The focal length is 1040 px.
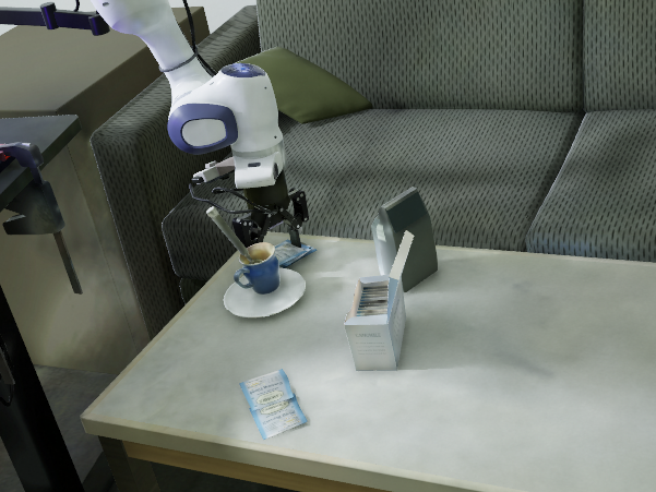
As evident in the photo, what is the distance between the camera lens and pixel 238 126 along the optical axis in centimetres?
169.6

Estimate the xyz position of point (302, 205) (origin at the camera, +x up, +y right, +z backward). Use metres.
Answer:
(0.071, -0.044, -1.842)

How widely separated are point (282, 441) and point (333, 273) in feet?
1.417

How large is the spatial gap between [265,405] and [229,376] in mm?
108

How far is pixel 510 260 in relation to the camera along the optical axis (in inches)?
67.99

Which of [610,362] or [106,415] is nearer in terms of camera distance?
[610,362]

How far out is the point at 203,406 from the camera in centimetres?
153.3

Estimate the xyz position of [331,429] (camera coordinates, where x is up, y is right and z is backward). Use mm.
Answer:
(-253, 4, -1434)

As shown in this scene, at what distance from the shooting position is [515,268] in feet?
5.580

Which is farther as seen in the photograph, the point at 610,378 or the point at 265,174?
the point at 265,174

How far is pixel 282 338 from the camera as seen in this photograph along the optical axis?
5.411 feet

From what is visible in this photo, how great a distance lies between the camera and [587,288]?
1614 mm

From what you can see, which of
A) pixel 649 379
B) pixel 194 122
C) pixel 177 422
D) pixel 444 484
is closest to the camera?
pixel 444 484

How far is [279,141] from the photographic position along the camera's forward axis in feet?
5.687

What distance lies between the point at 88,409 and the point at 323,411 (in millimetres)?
372

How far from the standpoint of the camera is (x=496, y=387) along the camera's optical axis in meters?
1.446

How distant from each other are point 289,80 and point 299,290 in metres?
0.761
